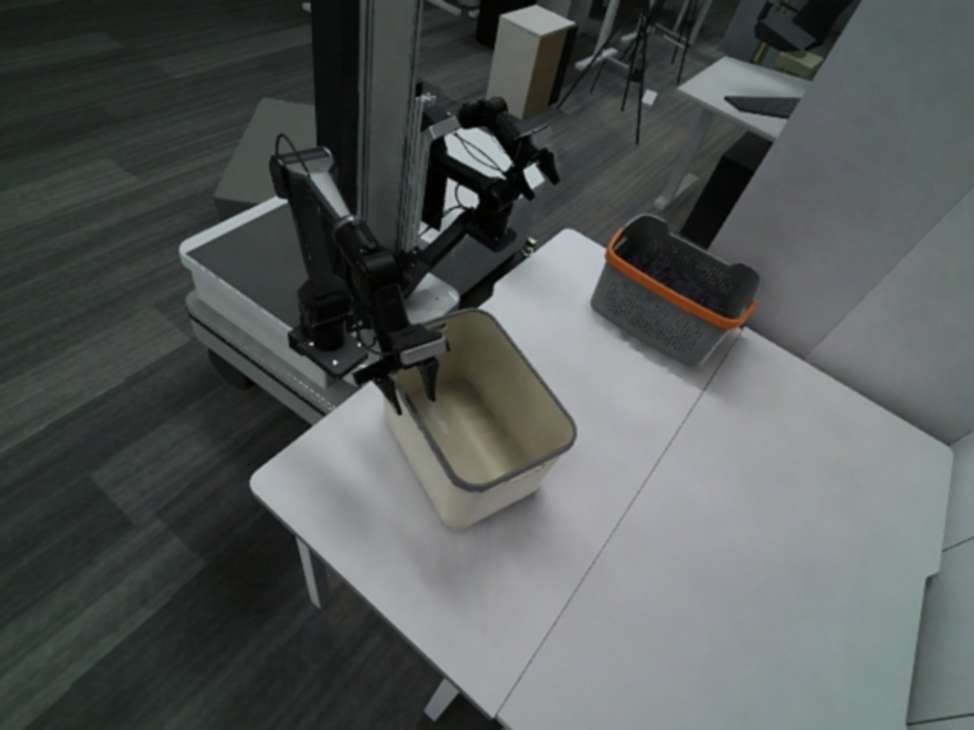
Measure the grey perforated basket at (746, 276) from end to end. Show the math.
True size ≈ 35.4 cm
Endpoints: (604, 255), (738, 326)
Size in the image = √((738 - 604)² + (326 - 255)²) = 152 px
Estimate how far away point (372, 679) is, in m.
1.484
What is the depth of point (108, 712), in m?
1.341
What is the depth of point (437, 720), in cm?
145.1
